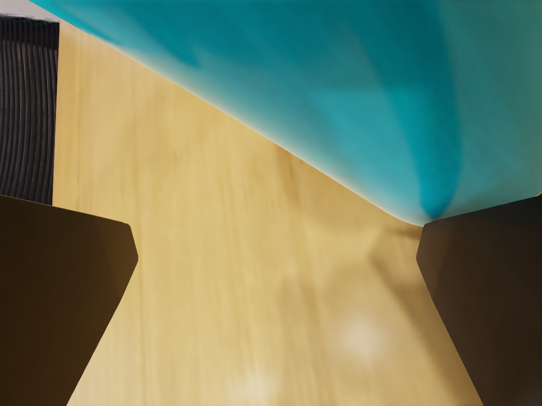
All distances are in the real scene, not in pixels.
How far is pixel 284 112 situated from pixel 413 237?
86mm

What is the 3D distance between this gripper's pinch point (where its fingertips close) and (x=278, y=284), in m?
0.086

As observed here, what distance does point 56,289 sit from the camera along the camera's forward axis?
0.069 meters

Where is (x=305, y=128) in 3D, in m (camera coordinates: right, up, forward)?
(0.006, 0.013, 0.068)

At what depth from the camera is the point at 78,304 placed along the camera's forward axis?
0.076 m

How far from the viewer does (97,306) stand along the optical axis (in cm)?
8.3

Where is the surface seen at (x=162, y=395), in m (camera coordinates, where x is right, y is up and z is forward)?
(-0.068, -0.121, 0.255)

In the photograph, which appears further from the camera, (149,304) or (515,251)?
(149,304)

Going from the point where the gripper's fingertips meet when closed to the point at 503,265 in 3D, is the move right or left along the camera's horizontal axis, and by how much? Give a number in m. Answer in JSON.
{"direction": "right", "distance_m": 0.036}

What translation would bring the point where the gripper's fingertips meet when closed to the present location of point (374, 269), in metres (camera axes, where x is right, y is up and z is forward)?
(0.036, -0.014, 0.042)

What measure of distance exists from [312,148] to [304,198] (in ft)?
0.330

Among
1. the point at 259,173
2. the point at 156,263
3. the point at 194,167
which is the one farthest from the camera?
the point at 156,263

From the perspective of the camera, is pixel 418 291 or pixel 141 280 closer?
pixel 418 291

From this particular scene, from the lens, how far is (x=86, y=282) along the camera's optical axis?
7.8 cm

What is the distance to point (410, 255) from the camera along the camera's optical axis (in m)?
0.133

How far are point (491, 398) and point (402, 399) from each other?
6.9cm

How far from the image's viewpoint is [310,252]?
0.554ft

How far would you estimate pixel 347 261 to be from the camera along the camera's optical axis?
0.153 meters

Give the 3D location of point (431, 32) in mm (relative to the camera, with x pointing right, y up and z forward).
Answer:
(21, 22, 51)

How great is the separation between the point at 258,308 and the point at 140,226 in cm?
15.4

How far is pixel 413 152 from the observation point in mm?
71

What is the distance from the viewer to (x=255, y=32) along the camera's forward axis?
0.049m

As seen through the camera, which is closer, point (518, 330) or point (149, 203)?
point (518, 330)

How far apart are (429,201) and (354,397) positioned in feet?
0.298

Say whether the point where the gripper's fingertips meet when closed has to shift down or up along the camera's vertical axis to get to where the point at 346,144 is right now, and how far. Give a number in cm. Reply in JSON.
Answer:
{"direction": "up", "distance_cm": 1.9}

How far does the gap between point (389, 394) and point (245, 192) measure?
116 millimetres

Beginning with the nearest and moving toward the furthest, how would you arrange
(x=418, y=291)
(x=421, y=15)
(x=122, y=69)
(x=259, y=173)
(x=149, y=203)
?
(x=421, y=15) → (x=418, y=291) → (x=259, y=173) → (x=149, y=203) → (x=122, y=69)
